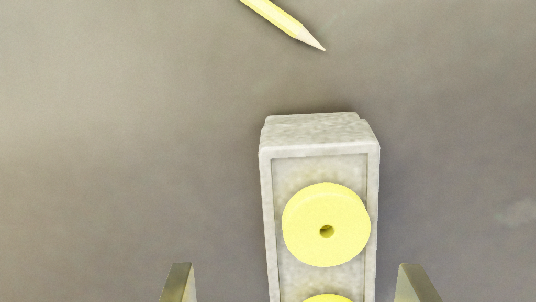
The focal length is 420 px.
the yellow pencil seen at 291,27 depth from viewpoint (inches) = 7.8
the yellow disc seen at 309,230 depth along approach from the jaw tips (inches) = 1.0
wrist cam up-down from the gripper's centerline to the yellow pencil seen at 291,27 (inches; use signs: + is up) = 3.0
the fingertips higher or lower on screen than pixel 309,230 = lower
